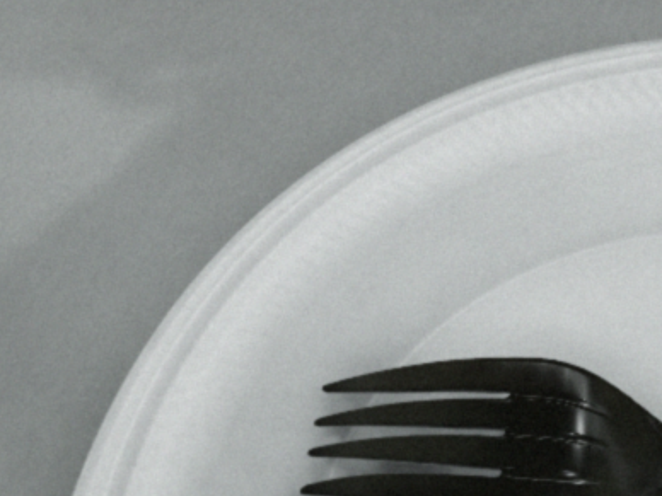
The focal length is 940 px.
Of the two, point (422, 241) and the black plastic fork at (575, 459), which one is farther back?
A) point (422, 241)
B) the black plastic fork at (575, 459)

A)

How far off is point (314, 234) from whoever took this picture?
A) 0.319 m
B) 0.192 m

B)

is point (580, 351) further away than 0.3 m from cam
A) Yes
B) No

B)

